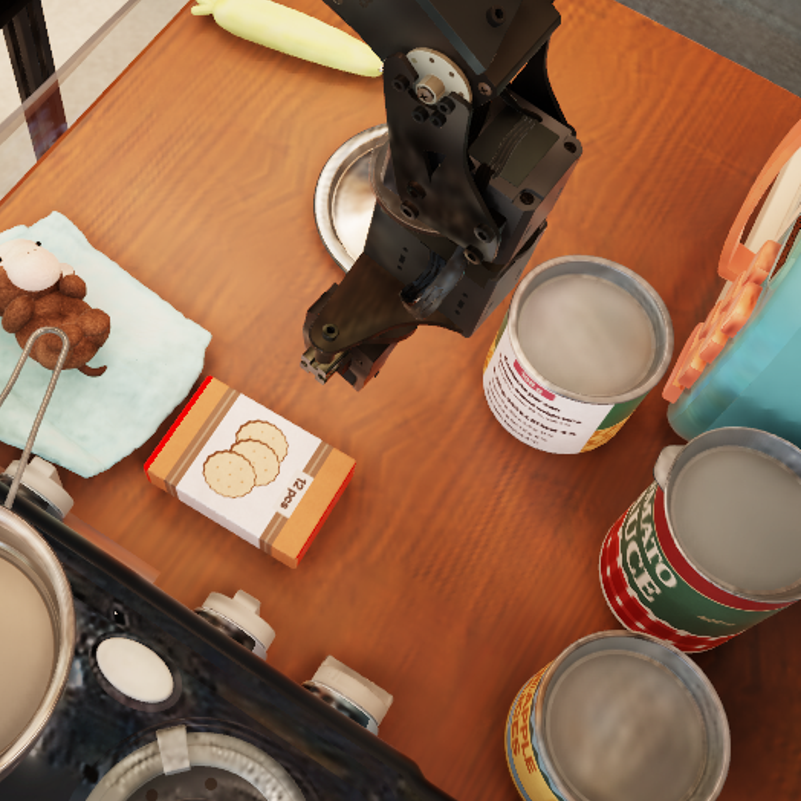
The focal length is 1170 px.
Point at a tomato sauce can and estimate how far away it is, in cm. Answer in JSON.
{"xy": [665, 606], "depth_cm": 42.2}
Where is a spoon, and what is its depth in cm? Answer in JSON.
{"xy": [317, 35], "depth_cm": 56.7}
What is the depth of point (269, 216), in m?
0.538
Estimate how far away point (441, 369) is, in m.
0.508
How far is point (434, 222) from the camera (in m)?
0.336
